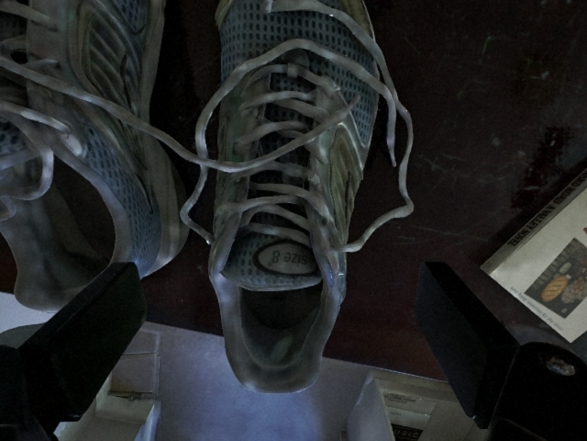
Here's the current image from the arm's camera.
Question: Camera-to-surface at x=24, y=318 range in cm? Number only.
Answer: 75.8

Question: what is distance of the surface at x=174, y=412 to the camera
I need it in cm. Number only.
Answer: 138.7

Question: Guess how far the surface at x=123, y=309 is from the lens. I need it in cm. Number only.
Answer: 8.9

Question: Measure how far the surface at x=34, y=337 and the surface at x=24, y=318 are from each other. I need it in cm. Number only.
Answer: 92.9

Question: does the surface at x=421, y=383 exceed 100 cm in distance from the camera
Return a boolean.
Answer: True

Question: Need depth of the surface at x=49, y=205 from the camera. I need it in cm. Number only.
Answer: 20.6

Question: What's the depth of the surface at x=545, y=303 in this frame in cm? Number only.
Answer: 26.3

